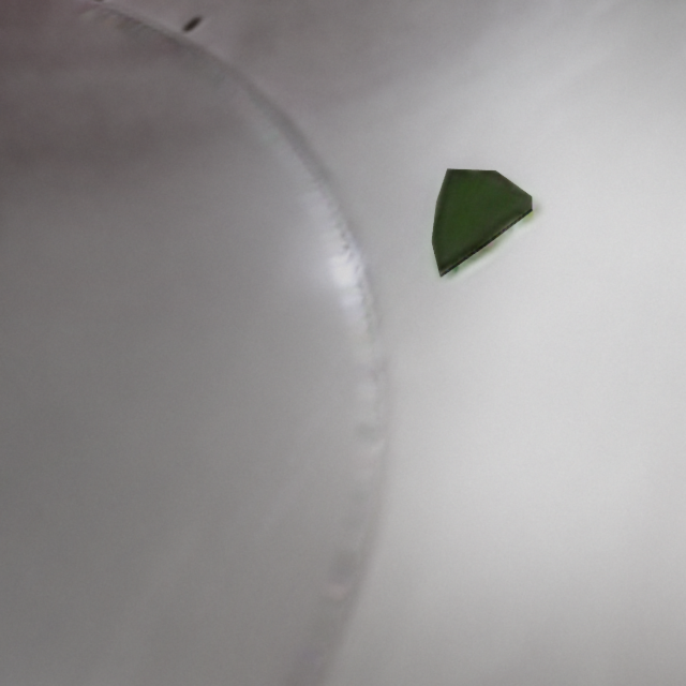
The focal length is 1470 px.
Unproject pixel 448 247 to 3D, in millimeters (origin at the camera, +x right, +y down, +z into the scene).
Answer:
(25, -23, 355)

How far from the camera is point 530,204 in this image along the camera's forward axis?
35.9cm

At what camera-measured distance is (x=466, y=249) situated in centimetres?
35.4

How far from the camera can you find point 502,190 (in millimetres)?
362

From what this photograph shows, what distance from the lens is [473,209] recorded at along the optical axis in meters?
0.36

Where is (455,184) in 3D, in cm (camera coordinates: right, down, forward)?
(2.8, -3.9, 36.5)

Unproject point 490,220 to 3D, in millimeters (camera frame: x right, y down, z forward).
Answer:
(36, -30, 357)

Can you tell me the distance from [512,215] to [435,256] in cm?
2.2

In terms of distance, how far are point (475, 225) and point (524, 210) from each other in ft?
0.04

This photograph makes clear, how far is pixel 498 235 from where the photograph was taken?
1.168ft

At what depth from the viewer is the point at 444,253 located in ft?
1.16

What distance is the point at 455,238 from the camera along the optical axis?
356 millimetres

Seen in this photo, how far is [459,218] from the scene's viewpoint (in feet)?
1.18

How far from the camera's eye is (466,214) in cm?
35.9

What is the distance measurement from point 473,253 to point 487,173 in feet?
0.08
